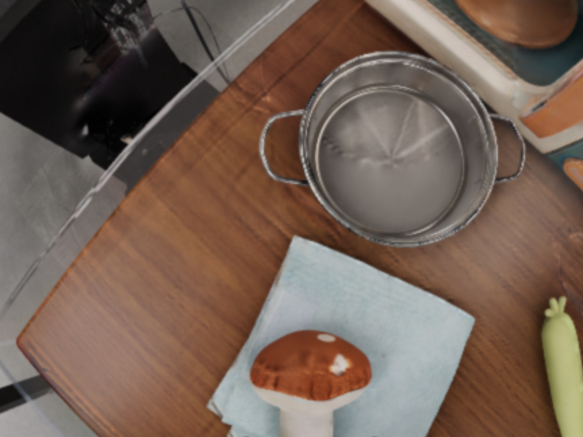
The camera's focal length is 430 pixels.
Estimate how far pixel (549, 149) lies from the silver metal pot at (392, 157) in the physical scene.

9.5 centimeters

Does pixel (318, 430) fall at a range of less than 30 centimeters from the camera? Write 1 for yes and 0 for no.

1

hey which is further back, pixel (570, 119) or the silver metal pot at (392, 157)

the silver metal pot at (392, 157)

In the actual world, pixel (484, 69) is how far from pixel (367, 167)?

8.6 centimeters

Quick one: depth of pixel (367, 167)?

23.0 centimeters

